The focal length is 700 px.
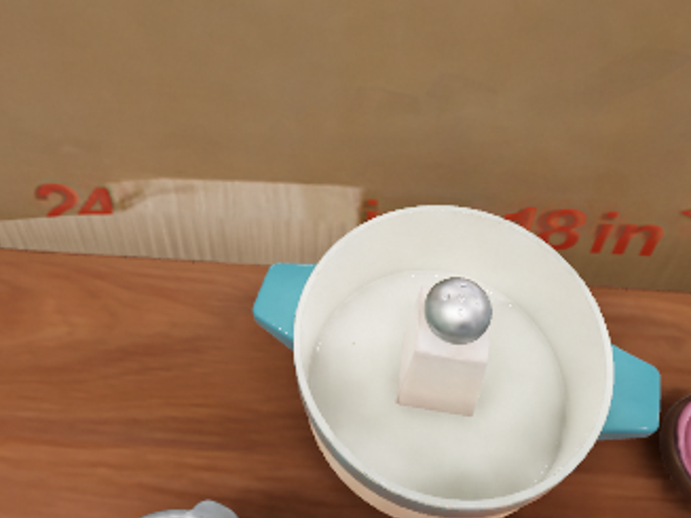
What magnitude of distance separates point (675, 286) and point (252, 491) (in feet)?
0.853

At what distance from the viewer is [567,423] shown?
1.049 feet

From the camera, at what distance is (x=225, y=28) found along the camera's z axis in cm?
28.9

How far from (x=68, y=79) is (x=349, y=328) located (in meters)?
0.178

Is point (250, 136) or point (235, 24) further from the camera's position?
point (250, 136)

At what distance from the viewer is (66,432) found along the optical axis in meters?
0.324

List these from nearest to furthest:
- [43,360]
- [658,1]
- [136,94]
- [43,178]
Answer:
[658,1] < [136,94] < [43,360] < [43,178]

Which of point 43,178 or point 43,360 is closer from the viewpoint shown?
point 43,360

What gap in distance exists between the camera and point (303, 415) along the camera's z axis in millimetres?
330

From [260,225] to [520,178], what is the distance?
0.463 ft

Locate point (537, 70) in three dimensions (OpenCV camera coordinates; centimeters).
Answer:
(8.4, -8.3, 29.9)

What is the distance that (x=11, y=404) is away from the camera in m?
0.330

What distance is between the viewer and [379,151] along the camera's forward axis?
340 mm

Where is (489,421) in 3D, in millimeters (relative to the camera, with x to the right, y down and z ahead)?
(63, 70, 325)

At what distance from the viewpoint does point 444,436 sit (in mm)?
321

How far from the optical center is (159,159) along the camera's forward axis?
351mm

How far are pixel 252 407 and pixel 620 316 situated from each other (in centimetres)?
18.5

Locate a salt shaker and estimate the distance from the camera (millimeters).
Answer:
(451,352), 279 millimeters
